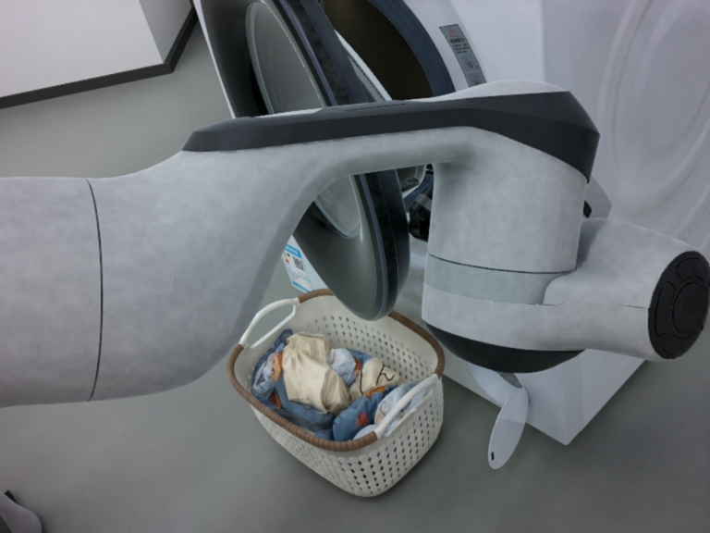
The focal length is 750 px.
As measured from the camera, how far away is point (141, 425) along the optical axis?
1.234 meters

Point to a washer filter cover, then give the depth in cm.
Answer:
(510,411), 94.4 cm

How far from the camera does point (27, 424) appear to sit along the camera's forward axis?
129.5 cm

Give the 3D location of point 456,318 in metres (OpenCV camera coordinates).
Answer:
(0.062, 0.032, 0.460)

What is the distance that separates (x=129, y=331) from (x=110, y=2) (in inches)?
88.40

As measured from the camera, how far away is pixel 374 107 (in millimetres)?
407

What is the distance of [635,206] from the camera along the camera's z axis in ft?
2.879

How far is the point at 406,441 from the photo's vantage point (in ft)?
3.241

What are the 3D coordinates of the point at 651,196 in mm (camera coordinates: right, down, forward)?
(356, -84, 897)

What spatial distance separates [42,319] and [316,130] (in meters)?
0.159

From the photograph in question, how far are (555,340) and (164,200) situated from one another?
0.824ft

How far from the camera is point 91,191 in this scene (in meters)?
0.347

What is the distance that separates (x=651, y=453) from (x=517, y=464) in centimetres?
17.6

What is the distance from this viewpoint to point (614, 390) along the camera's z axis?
3.399 ft

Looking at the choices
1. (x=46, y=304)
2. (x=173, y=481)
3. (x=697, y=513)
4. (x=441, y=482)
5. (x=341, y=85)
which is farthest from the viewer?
(x=173, y=481)

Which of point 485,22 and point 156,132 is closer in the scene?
point 485,22

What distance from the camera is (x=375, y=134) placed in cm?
39.7

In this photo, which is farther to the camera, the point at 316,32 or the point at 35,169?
the point at 35,169

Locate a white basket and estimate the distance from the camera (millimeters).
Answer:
(245, 359), 1113 millimeters
